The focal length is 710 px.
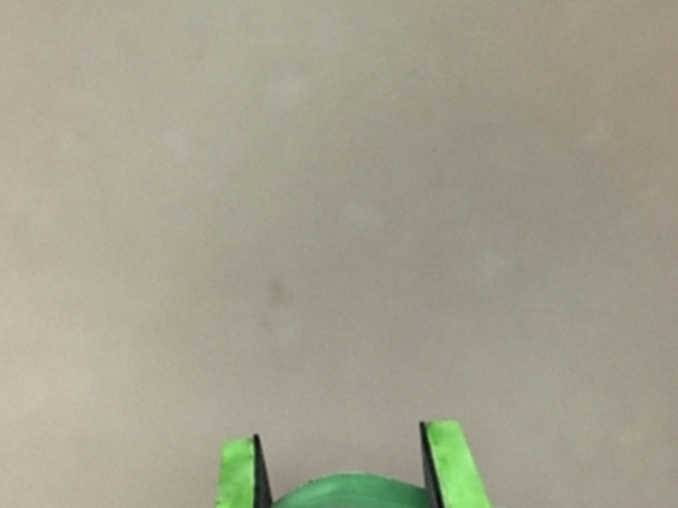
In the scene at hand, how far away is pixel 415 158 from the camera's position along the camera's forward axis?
275 mm

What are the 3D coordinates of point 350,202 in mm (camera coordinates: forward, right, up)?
(268, 4, 19)

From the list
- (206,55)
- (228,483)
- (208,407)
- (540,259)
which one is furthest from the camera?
(206,55)

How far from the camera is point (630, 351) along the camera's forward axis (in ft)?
0.79

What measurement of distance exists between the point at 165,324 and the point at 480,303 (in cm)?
11.0

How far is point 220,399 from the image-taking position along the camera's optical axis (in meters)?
0.24

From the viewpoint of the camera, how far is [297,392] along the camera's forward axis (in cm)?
23.7

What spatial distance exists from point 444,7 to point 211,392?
18.9 cm

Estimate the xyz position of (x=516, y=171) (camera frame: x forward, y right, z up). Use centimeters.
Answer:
(27.1, 6.6, 3.1)

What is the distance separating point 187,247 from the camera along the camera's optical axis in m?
0.26

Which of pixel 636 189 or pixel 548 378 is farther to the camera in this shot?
pixel 636 189

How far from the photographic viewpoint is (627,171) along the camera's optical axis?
27.0cm

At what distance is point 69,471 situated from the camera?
22.7 centimetres

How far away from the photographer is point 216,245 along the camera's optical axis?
0.26 m

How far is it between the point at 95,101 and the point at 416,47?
137 mm

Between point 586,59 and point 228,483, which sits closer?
point 228,483

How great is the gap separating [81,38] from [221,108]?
0.08 m

